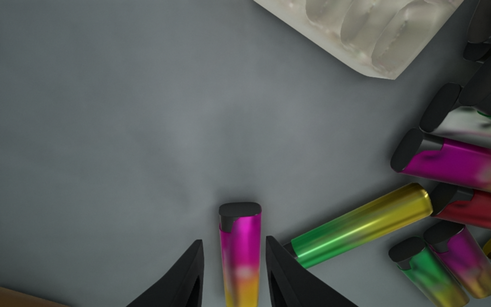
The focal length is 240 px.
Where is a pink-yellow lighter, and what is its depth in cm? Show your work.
Position in the image: (448, 238)
Edge pixels: (449, 269), (479, 246)
Size in the image = sqrt((479 - 449)^2 + (269 - 246)^2) = 38 px
Actual size: about 2.2 cm
Distance = focal length * actual size / size in the image = 240 * 2.2 / 38 = 13.9 cm
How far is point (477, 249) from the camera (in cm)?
13.5
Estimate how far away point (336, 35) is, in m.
0.07
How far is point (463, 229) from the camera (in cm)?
12.6
